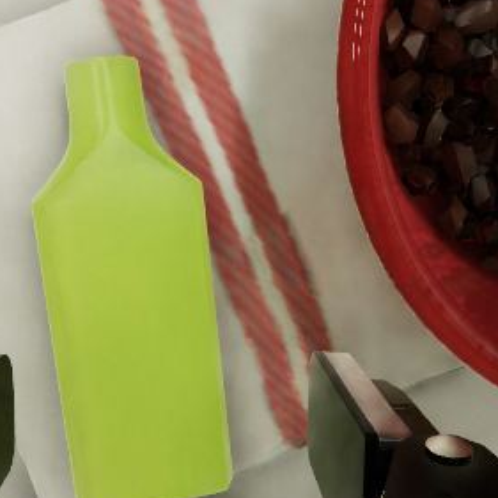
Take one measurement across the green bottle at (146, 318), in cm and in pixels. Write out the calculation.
Physical span ≈ 4.1 cm
Endpoints: (51, 333), (215, 308)
Apparent span = √((215 − 51)² + (333 − 308)²) = 166 px
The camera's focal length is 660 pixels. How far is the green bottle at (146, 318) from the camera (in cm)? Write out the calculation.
Depth = focal length × physical span ÷ apparent span = 660 × 4.1 ÷ 166 = 16.3 cm
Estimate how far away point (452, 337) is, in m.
0.136
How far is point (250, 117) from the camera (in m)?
0.181
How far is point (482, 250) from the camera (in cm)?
17.6
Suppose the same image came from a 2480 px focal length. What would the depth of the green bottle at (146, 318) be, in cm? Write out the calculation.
Depth = focal length × physical span ÷ apparent span = 2480 × 4.1 ÷ 166 = 61.3 cm
